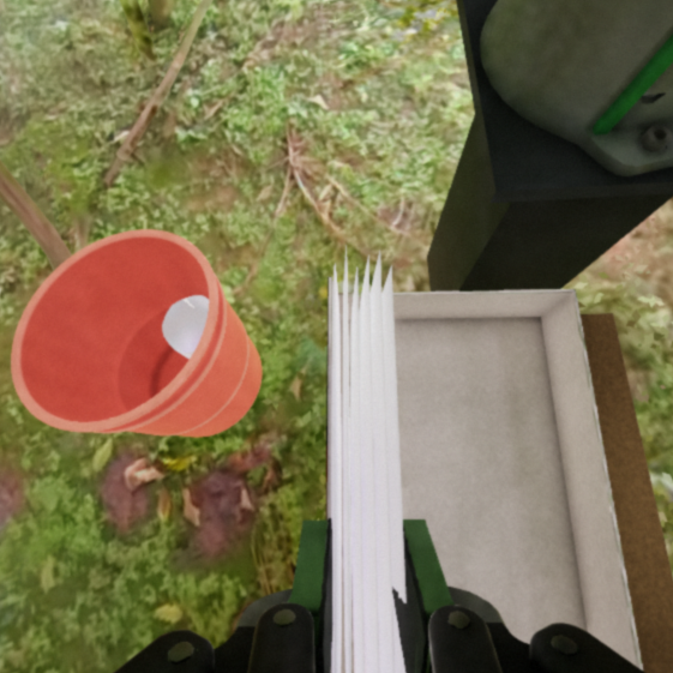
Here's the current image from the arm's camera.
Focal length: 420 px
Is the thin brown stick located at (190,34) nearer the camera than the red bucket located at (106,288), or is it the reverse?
red bucket
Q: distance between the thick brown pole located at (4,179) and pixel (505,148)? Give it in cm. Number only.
77.1
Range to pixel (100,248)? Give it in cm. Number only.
60.7
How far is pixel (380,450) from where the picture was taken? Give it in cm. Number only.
13.1
